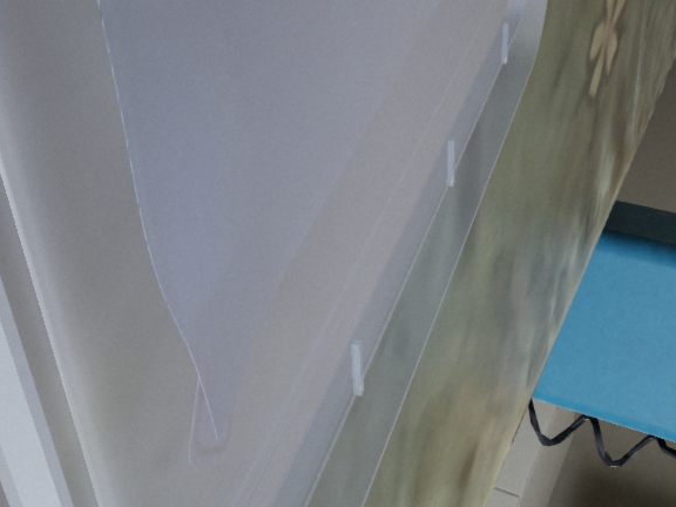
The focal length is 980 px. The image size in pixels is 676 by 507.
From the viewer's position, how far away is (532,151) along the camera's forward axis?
0.42 meters

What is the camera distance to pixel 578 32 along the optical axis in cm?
44.4

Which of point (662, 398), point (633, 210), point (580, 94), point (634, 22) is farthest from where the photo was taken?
point (633, 210)

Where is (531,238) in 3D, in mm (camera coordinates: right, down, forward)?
(90, -7, 459)

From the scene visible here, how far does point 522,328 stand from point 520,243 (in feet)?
0.21

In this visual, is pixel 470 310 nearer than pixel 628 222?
Yes

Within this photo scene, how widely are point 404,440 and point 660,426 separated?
1.346ft

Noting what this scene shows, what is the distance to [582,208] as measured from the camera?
0.56m

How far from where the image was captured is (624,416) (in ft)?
2.35

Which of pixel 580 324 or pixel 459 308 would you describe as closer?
pixel 459 308

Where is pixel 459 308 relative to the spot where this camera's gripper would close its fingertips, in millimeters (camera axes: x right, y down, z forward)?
(51, 23, 303)

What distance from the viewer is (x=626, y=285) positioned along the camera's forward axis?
696 millimetres

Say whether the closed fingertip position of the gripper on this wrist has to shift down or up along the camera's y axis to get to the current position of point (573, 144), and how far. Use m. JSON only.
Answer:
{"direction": "up", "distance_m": 0.052}

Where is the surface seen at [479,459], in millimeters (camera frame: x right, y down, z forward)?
(68, 99, 473)

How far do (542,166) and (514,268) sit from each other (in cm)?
4.8

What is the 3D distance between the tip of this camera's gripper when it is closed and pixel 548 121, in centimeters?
37.7

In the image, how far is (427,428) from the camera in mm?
379

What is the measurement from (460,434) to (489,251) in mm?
85

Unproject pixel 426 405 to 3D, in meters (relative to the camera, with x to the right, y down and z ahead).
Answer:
(0.033, 0.057, 0.370)

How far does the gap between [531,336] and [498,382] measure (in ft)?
0.17

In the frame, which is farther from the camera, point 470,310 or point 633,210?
point 633,210

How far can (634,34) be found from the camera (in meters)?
0.57

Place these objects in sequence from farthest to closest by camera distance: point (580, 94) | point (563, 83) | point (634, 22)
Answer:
1. point (634, 22)
2. point (580, 94)
3. point (563, 83)

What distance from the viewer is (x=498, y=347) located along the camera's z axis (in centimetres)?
45.2

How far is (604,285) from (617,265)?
0.057 feet

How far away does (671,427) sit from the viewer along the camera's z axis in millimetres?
702
